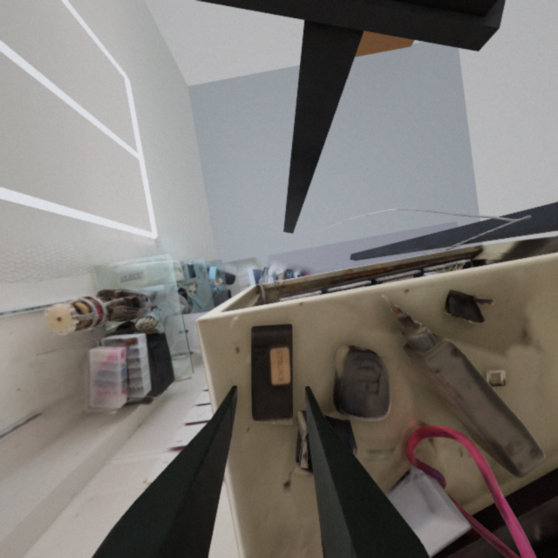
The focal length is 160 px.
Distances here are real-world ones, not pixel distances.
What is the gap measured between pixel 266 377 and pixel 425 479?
0.145 m

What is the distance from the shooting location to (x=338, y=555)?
0.058 metres

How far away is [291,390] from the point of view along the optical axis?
12.8 centimetres

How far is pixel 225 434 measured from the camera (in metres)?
0.094

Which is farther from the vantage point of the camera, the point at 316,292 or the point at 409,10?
the point at 316,292

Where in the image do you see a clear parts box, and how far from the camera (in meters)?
[111,362], 0.560 meters

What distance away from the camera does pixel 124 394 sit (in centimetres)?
57.7

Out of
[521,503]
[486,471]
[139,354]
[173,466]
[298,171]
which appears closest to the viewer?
[173,466]

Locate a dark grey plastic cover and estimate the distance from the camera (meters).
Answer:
[366, 391], 0.123 meters

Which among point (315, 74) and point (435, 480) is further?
point (315, 74)

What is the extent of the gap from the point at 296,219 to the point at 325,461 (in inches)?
25.41

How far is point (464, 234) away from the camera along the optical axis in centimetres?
55.3

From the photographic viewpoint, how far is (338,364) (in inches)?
4.88

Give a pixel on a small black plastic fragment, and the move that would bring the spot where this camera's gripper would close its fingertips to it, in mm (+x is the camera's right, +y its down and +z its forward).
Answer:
(465, 302), offset (153, -73, 10)

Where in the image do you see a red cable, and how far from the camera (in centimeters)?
(472,449), 10.2 centimeters

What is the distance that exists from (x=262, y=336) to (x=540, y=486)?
258 mm

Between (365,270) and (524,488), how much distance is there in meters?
0.321

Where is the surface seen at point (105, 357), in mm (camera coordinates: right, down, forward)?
(-600, 274, 559)

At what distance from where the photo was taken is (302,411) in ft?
0.425

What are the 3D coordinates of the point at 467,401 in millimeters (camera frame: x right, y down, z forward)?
(127, 82, 108)

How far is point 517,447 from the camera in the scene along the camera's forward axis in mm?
106

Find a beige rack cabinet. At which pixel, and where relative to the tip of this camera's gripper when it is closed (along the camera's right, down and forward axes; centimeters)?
[509,249], offset (46.6, -15.0, 20.4)

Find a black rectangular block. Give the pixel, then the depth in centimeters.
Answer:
[268,390], 12.8 centimeters
